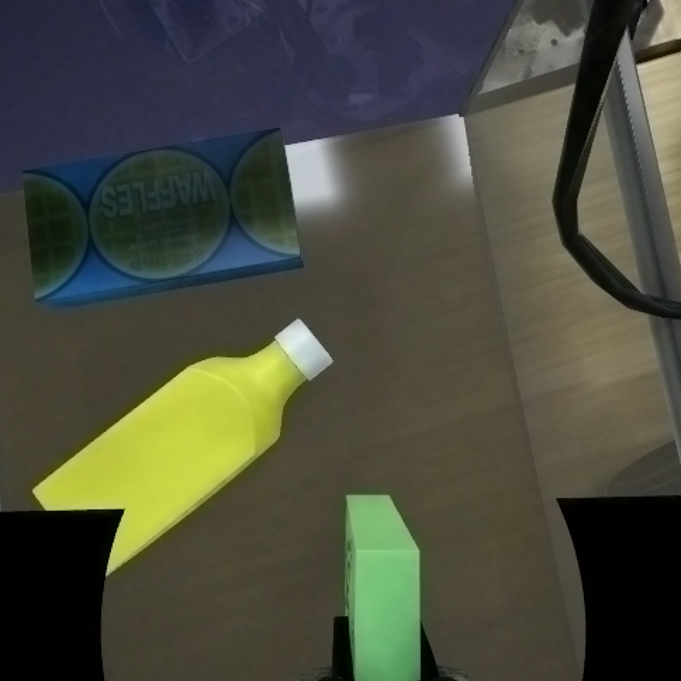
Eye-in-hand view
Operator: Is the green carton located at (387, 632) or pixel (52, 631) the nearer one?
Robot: Pixel (52, 631).
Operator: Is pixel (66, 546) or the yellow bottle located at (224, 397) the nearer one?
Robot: Pixel (66, 546).
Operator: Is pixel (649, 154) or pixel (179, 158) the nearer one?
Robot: Pixel (649, 154).
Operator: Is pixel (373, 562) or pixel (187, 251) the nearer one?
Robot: Pixel (373, 562).
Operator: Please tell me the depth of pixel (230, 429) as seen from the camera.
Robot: 18.5 cm.
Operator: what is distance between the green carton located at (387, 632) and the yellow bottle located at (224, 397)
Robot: 10.5 cm.
